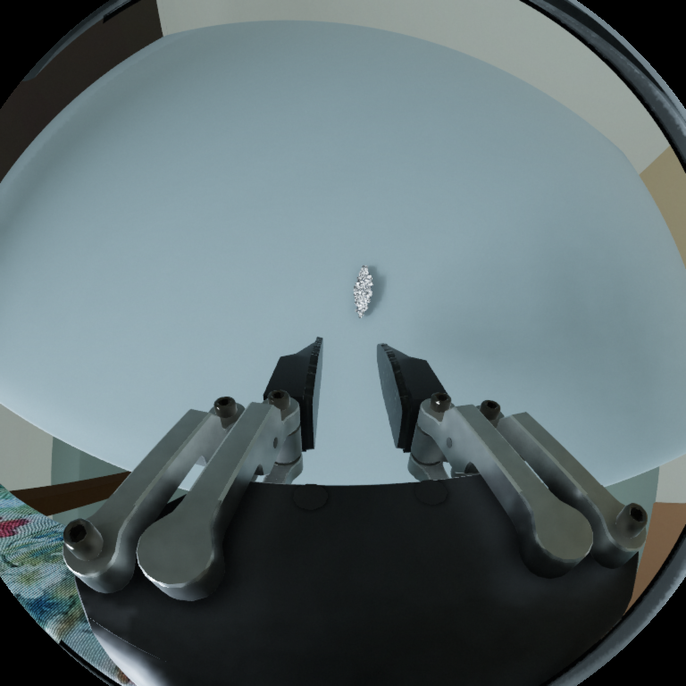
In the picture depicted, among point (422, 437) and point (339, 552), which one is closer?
point (339, 552)

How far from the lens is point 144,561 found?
2.1 centimetres

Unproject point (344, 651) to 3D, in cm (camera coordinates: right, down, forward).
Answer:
(0.0, 3.5, 1.9)

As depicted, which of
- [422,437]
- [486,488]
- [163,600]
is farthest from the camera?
[422,437]

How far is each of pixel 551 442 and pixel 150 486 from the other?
0.232 ft

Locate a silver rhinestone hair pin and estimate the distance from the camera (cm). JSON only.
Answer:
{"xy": [361, 288], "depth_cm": 20.9}

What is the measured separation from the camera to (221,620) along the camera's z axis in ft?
0.07

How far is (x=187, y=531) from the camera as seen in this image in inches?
1.06

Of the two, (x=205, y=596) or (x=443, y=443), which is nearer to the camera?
(x=205, y=596)

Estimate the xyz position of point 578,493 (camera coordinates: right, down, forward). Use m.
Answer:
(0.039, 0.025, 0.032)

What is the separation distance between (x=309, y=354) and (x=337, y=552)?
76 millimetres

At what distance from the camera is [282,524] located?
37 millimetres

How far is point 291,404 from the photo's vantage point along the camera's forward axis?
2.72 inches

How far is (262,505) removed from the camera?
0.131 ft

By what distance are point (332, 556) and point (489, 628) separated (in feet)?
0.08

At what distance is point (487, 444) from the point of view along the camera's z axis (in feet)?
0.15

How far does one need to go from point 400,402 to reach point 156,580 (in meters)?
0.07

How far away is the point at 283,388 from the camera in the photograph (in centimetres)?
7.9
